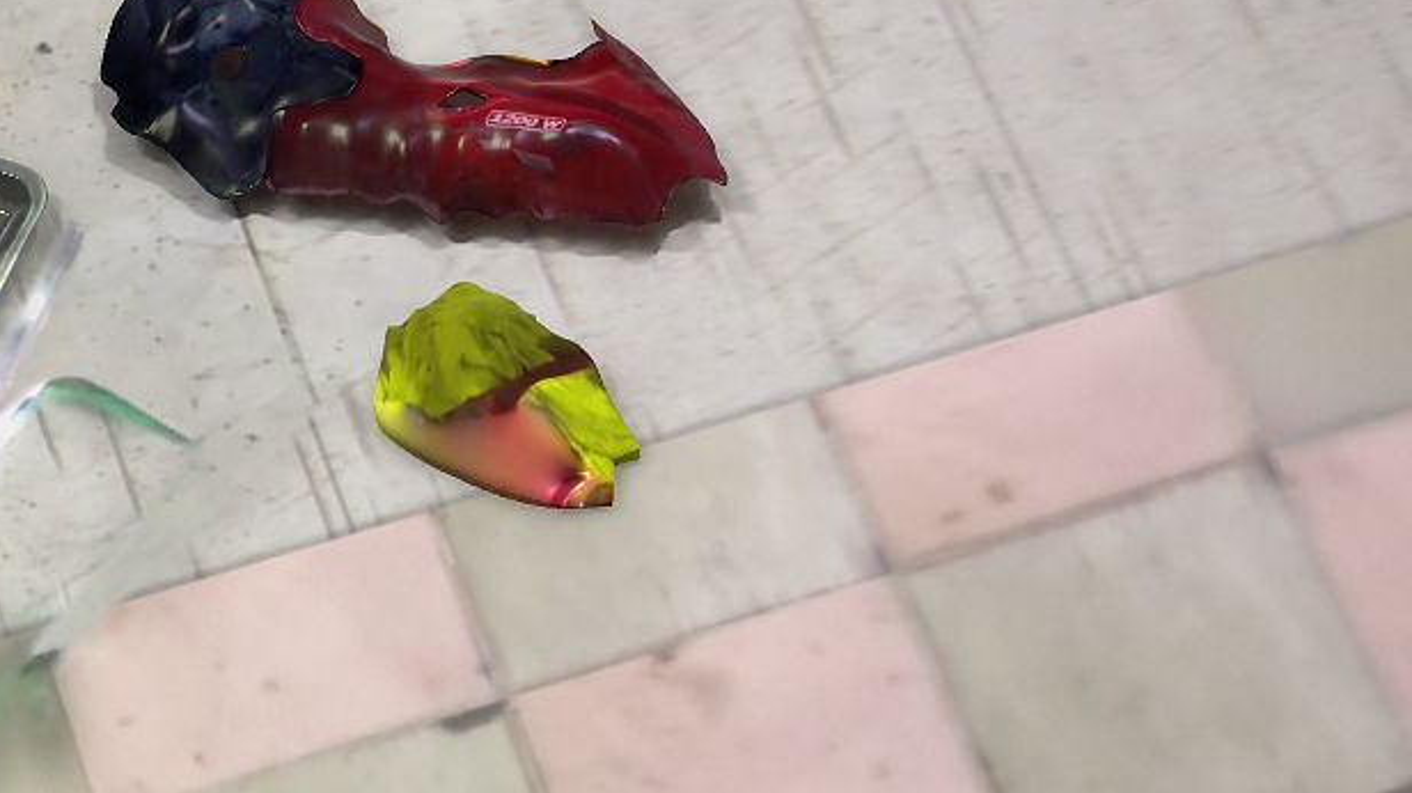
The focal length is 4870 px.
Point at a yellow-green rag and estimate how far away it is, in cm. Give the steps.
Pixel: (448, 356)
Edge pixels: (385, 334), (614, 465)
Apparent size = √((614 - 385)² + (465 - 334)²) = 264 px
Real size ≈ 19.9 cm
Distance = focal length × real size / apparent size = 4870 × 19.9 / 264 = 367.1 cm
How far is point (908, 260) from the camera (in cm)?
377.1
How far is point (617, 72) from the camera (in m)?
3.803
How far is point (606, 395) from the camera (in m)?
3.668
